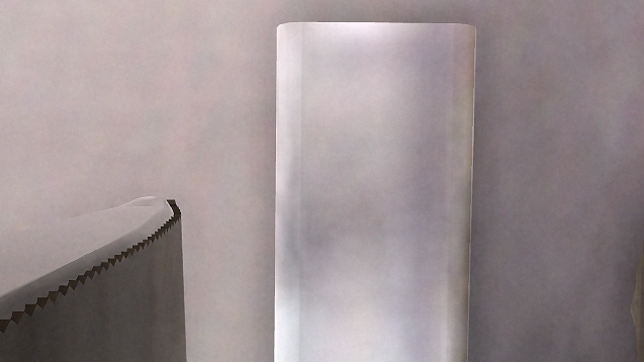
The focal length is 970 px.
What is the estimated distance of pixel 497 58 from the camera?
114 millimetres

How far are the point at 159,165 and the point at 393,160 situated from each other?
0.139ft

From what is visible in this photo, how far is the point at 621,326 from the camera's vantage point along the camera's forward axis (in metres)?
0.112

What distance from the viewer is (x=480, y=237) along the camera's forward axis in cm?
11.3

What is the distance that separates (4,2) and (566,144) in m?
0.068

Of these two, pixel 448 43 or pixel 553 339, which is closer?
pixel 448 43

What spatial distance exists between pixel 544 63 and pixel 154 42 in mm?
46

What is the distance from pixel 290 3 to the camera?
11.4 cm

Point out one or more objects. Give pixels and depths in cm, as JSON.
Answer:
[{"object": "long white bar", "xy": [404, 284], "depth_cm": 7.9}]

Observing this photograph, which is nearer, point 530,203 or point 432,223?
point 432,223

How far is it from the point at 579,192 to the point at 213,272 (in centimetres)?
4.3

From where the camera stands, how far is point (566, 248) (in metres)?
0.113

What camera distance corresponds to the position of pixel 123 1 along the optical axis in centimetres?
11.4

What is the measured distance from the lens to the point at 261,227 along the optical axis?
0.370ft

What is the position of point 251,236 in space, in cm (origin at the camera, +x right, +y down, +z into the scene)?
(-0.8, 0.6, 11.3)

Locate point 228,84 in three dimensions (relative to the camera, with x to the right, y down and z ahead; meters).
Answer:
(-0.011, -0.011, 0.114)

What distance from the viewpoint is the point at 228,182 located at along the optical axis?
0.113m
